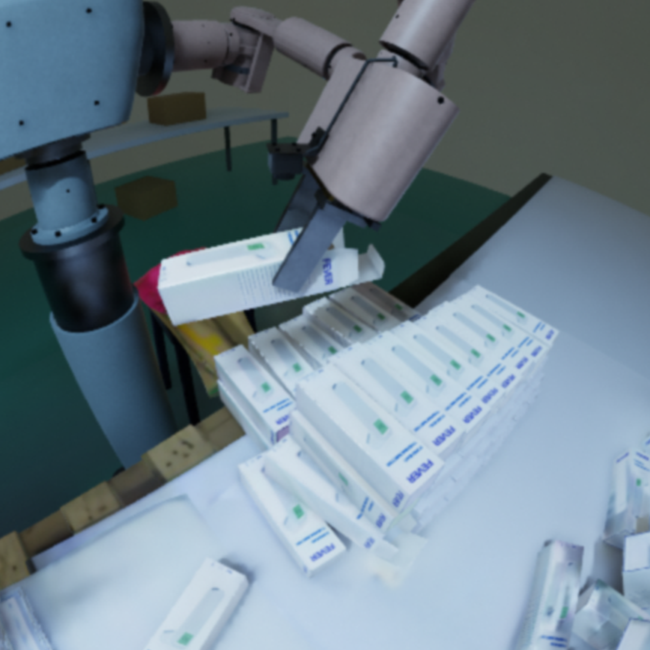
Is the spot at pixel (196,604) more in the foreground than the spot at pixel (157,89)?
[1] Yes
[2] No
[1]
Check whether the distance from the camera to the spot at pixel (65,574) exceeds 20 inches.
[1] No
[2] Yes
[1]
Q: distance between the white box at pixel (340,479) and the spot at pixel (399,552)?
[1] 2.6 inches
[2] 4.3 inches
[2]
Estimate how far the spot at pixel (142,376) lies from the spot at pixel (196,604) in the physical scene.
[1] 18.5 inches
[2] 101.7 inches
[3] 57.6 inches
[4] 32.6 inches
[1]
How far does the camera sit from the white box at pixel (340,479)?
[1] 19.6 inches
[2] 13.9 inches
[2]
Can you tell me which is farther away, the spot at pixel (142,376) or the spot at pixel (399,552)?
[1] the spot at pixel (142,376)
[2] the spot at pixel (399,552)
[1]
